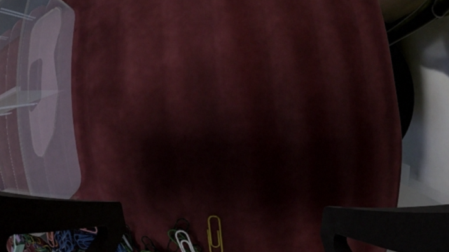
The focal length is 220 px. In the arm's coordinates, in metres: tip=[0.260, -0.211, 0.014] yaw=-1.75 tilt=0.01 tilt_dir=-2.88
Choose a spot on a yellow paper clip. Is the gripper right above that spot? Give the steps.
Yellow paper clip: pixel (218, 235)
Spot straight below the gripper: (223, 196)
Offset right in the picture ≈ -0.003 m
Offset up in the picture ≈ -0.024 m
Picture right, in the arm's axes = (cos(yaw), sin(yaw)) = (cos(-1.75), sin(-1.75)) = (-0.178, -0.984)
Picture up, in the arm's axes = (-sin(yaw), cos(yaw)) = (0.984, -0.178)
Move = offset right × picture right + offset up × picture up = -0.003 × (-0.178, -0.984) + (-0.024) × (0.984, -0.178) = (-0.023, 0.007) m
Target = tip + move = (0.260, -0.211) + (-0.023, 0.007) = (0.237, -0.204) m
Distance to move = √((-0.023)² + 0.007²) = 0.024 m
Lined up (within 0.02 m)? 0.024 ≥ 0.02, so no
